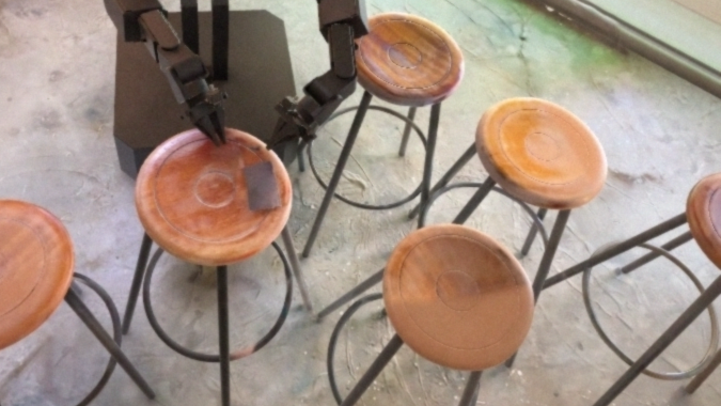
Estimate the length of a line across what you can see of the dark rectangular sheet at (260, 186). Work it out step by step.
Actual span ≈ 6.7 cm
Edges: (247, 189), (277, 183)
Span in the image = √((277 - 247)² + (189 - 183)²) = 31 px
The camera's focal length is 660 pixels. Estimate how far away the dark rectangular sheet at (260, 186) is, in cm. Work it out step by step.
Depth = focal length · actual span / span in the image = 660 · 6.7 / 31 = 142.6 cm
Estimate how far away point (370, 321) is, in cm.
207.7
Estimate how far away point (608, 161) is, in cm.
257.1
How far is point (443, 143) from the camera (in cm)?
253.9
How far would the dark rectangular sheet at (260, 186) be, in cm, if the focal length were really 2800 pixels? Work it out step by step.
Depth = focal length · actual span / span in the image = 2800 · 6.7 / 31 = 605.2 cm
